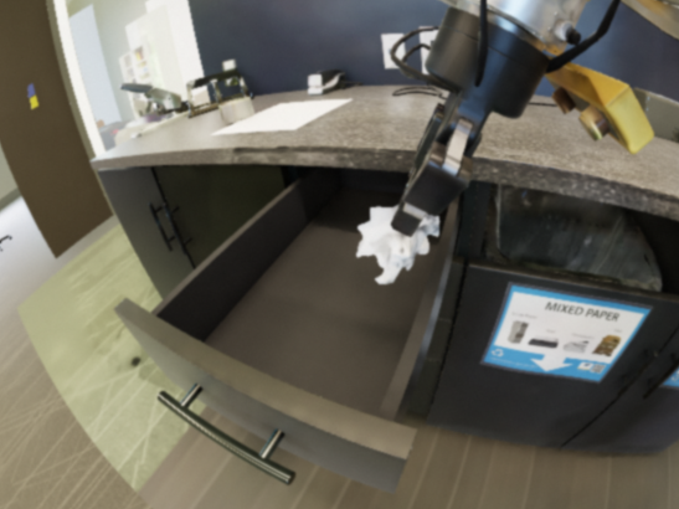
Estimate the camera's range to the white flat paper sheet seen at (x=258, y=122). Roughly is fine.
63 cm or so.

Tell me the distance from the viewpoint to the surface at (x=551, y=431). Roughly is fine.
Approximately 63 cm.

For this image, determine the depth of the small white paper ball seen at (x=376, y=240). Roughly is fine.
26 cm or so.

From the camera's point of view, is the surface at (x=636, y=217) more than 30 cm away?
yes

